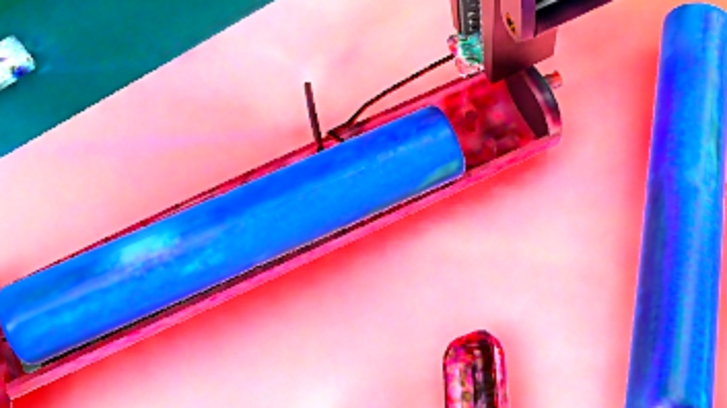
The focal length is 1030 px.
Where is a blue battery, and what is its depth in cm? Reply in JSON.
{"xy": [680, 359], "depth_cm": 28.6}
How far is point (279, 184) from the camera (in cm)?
30.6
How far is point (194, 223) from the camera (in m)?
0.30
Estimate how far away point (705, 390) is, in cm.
28.5
